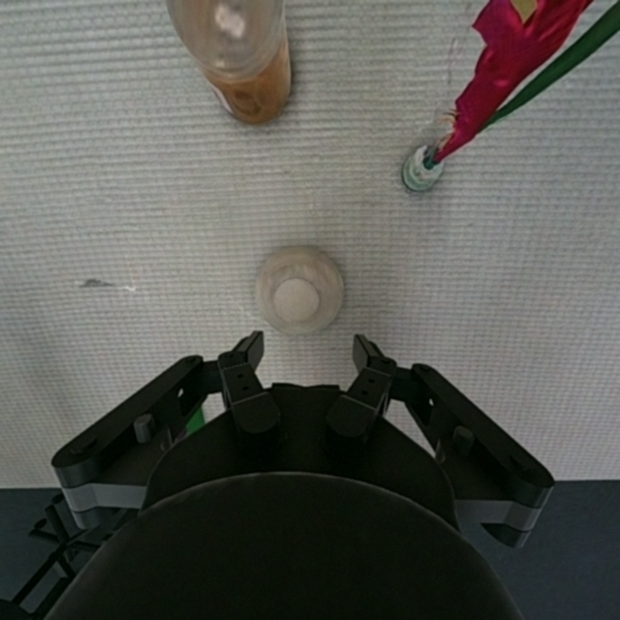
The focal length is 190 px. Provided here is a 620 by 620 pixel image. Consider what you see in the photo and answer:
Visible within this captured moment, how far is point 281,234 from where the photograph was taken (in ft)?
0.777

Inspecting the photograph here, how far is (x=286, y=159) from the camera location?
0.215 m

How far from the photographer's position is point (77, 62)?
0.196m

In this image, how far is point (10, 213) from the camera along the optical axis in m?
0.235

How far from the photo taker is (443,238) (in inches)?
9.26

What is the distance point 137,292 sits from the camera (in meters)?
0.259

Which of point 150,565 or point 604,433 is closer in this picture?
point 150,565

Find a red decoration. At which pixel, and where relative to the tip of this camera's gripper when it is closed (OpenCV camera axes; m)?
(532, 31), offset (0.090, -0.138, -0.078)

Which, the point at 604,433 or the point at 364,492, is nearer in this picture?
the point at 364,492

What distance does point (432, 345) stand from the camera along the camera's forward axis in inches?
10.75

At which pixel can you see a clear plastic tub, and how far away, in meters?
(241, 98), 0.170 meters

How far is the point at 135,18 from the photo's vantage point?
7.33 inches

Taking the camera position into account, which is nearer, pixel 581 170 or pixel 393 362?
pixel 393 362

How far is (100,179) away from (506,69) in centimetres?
36.7

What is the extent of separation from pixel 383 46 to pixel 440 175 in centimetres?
13.6

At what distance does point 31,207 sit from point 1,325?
18.7cm

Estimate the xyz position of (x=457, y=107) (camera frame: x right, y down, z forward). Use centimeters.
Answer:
(9.4, -12.9, 12.1)

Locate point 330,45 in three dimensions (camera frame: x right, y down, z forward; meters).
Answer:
(0.021, -0.264, 0.189)

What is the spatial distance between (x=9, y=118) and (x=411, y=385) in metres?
0.471
